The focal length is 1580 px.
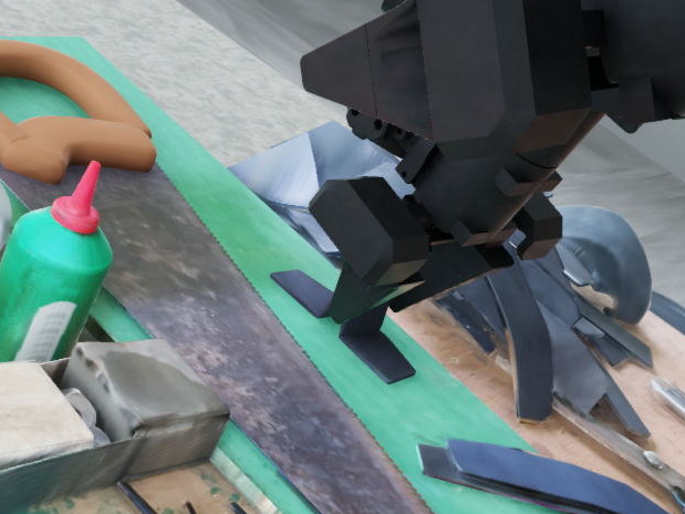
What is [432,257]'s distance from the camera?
3.173ft

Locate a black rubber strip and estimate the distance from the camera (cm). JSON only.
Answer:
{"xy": [381, 349], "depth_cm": 96.1}

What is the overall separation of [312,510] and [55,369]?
0.146 metres

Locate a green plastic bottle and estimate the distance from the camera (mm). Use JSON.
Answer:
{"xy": [14, 309], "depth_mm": 797}

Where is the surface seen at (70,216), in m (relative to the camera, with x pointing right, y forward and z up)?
(-0.136, 0.789, 0.020)

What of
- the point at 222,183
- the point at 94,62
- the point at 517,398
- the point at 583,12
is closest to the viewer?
the point at 583,12

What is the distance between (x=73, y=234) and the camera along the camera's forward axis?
2.591 feet

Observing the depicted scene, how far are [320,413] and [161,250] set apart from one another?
5.96 inches

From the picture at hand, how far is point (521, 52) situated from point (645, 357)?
771 millimetres

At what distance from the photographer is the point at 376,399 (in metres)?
0.912

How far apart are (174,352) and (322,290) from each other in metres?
0.206

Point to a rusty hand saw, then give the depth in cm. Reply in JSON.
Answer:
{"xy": [366, 496], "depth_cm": 81.5}

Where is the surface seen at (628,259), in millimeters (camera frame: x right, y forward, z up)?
(210, 1179, -2)

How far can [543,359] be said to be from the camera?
39.72 inches

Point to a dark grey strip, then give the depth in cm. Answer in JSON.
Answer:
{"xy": [525, 314], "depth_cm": 101.6}

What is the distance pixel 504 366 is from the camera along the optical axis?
1033 millimetres

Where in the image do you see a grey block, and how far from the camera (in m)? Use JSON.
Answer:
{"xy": [144, 371], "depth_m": 0.770}

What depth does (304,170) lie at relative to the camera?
110.9 centimetres

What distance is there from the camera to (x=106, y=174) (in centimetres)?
99.2

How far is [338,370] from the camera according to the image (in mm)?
921

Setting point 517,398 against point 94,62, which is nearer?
point 517,398

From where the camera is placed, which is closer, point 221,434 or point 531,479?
point 221,434
